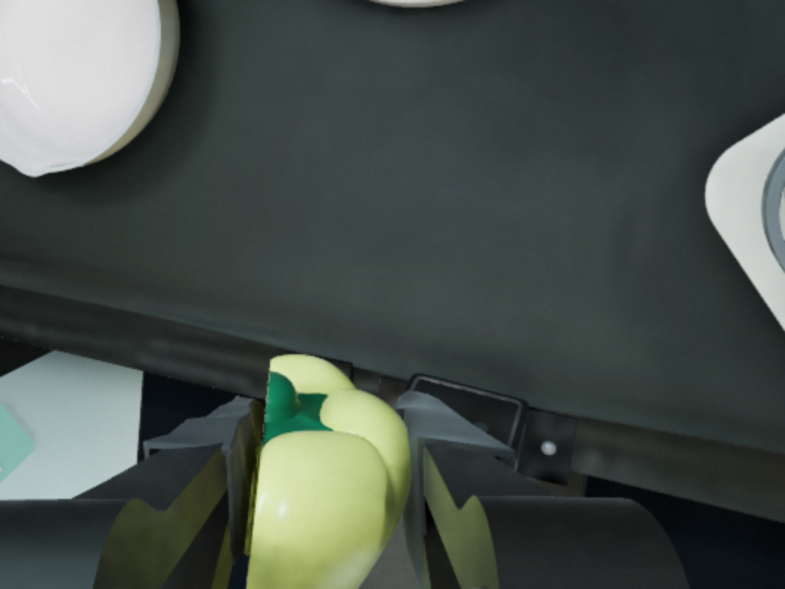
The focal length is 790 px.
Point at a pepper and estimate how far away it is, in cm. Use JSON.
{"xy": [348, 505], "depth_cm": 11.7}
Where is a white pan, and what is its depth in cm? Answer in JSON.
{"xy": [74, 80], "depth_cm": 36.7}
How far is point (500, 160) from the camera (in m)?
0.312
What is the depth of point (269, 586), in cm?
11.3
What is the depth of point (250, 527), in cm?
12.9
